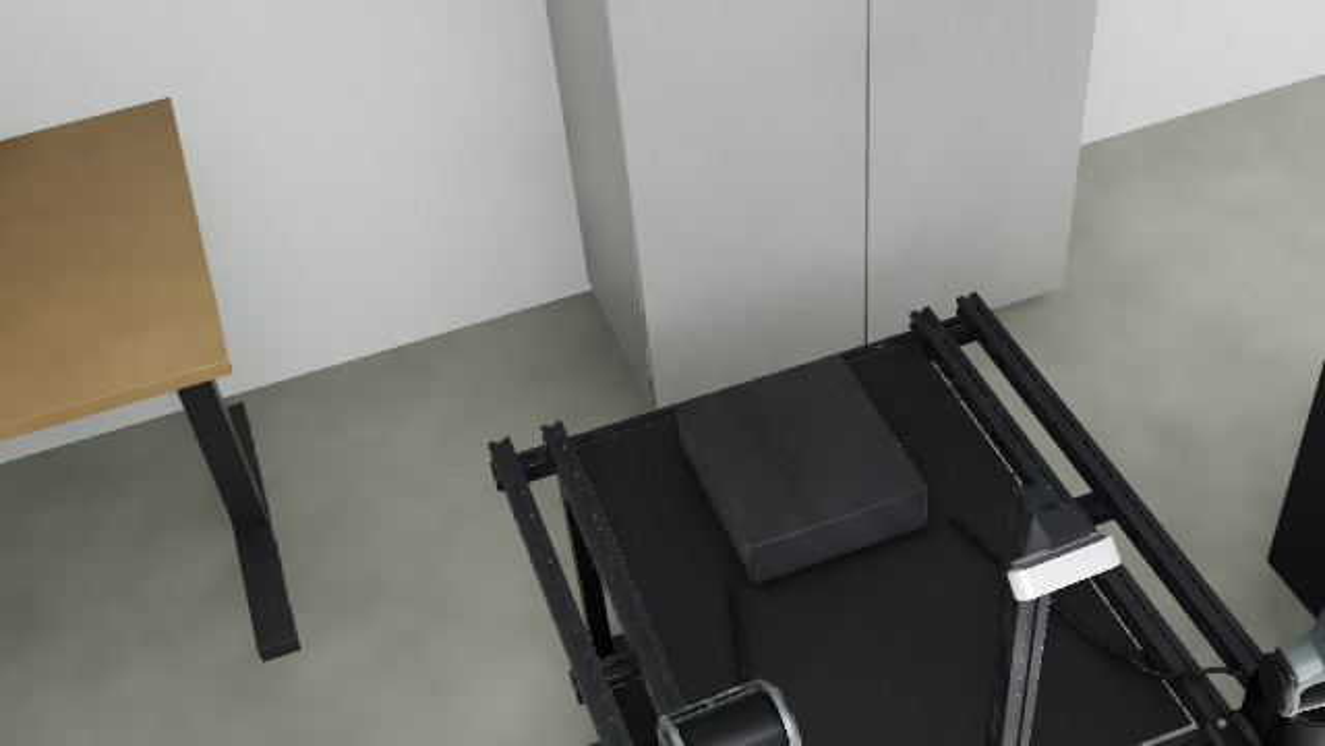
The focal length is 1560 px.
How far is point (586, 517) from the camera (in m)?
1.935
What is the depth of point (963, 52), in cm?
273.6
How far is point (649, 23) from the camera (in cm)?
247.9
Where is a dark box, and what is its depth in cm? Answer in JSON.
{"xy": [789, 458], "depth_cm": 191.4}
